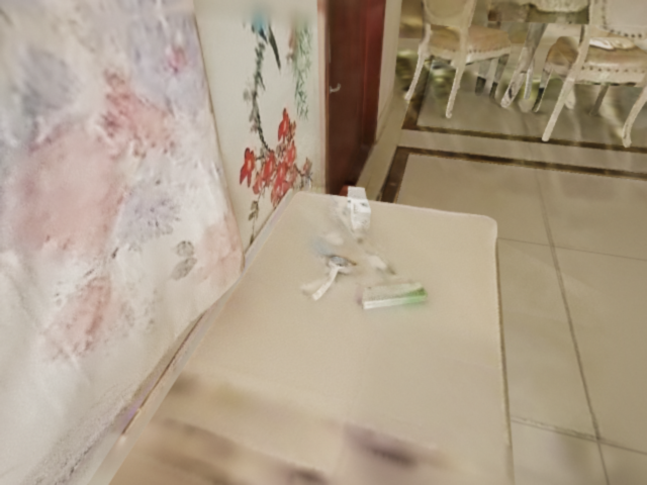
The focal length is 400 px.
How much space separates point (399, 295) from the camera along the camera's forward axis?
681 millimetres

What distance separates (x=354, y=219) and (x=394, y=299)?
0.746 feet

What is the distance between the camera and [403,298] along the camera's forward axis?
68.0 cm

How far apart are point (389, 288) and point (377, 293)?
0.083 feet

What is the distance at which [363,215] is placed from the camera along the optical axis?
82.5 centimetres

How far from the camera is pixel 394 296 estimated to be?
0.680 metres

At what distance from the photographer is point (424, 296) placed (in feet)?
2.249

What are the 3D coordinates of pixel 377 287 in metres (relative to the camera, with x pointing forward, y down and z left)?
(0.697, 0.079, -0.095)

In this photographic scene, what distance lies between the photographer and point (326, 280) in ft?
2.387

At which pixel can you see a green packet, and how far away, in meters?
[387, 293], 0.685 meters

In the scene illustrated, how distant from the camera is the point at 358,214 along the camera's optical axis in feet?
2.721

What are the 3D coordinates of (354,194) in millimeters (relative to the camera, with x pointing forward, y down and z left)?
(870, -106, -68)

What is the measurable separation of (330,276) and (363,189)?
0.248 metres

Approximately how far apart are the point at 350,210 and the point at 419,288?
0.273 metres

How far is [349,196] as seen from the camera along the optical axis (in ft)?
2.854

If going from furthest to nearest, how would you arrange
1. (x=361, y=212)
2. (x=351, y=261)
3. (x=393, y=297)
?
(x=361, y=212)
(x=351, y=261)
(x=393, y=297)

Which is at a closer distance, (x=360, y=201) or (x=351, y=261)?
(x=351, y=261)
